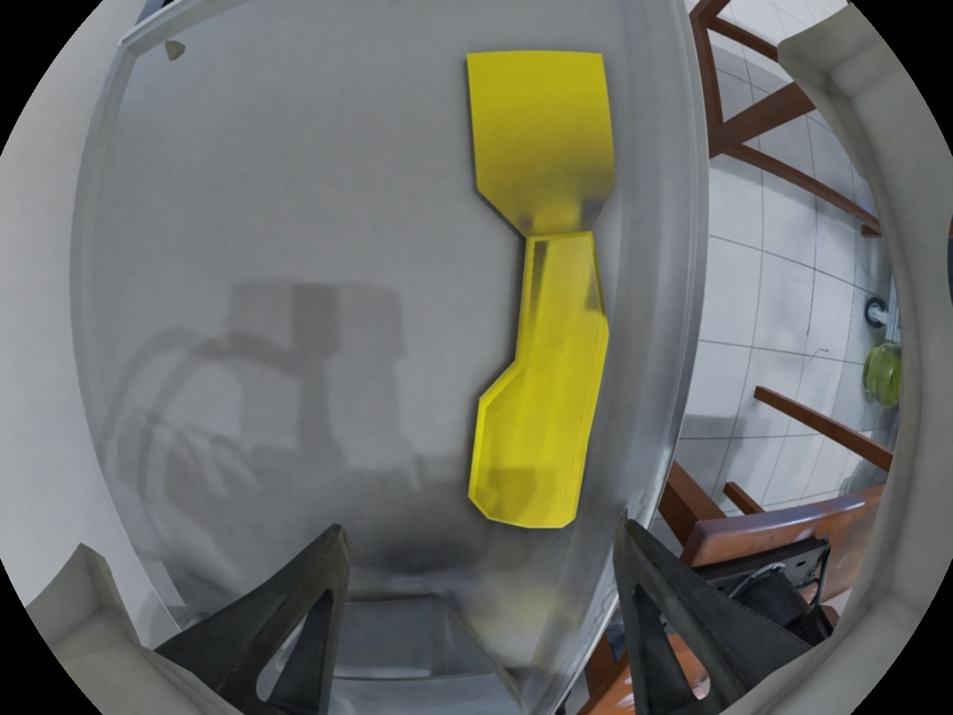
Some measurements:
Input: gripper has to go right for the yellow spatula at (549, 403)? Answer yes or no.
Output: Yes
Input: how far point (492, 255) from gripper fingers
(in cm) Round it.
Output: 10 cm
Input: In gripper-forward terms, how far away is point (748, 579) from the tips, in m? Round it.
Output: 0.03 m
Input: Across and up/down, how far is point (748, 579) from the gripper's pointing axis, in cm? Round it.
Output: Right by 22 cm, then down by 15 cm
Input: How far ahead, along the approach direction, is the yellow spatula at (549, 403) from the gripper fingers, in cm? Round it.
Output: 5 cm
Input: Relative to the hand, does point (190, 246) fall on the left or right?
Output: Left
